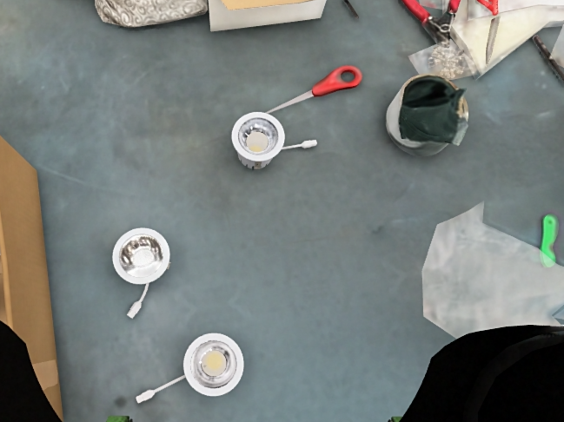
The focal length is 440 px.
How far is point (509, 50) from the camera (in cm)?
62.9
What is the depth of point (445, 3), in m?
0.651
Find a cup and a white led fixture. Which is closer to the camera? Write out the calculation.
Cup: at (433, 106), depth ≈ 55.2 cm
White led fixture: at (214, 370), depth ≈ 49.4 cm
Comparison: 49.4 < 55.2
Closer: white led fixture
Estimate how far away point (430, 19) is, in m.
0.639
